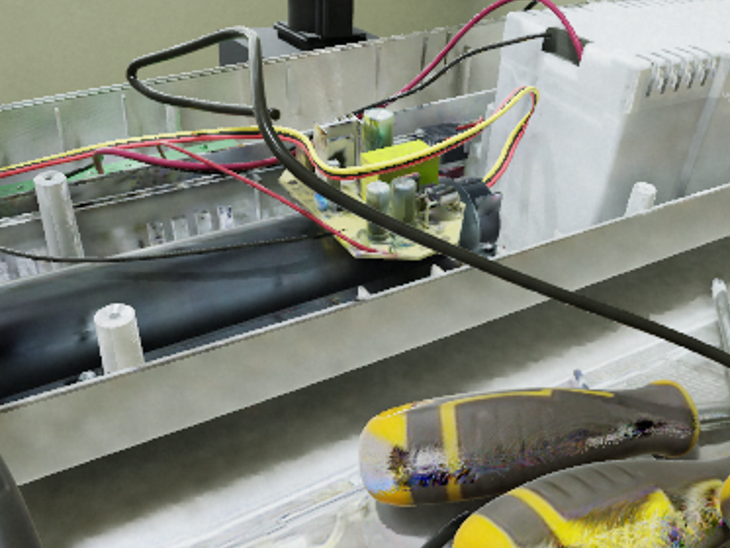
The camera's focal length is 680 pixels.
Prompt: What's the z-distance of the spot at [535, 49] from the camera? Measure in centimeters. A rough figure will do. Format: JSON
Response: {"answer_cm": 25}

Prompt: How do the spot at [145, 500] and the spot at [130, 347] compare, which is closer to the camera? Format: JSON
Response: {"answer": "spot at [130, 347]"}

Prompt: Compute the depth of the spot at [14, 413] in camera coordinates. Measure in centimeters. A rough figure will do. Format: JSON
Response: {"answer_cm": 16}

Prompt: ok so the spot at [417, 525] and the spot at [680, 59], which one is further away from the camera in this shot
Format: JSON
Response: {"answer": "spot at [680, 59]"}

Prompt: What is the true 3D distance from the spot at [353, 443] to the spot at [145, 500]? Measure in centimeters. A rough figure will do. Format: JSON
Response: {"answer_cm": 6}

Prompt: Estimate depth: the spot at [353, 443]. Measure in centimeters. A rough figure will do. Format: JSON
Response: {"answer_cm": 21}

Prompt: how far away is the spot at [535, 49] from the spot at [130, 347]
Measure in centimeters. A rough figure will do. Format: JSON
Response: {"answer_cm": 18}

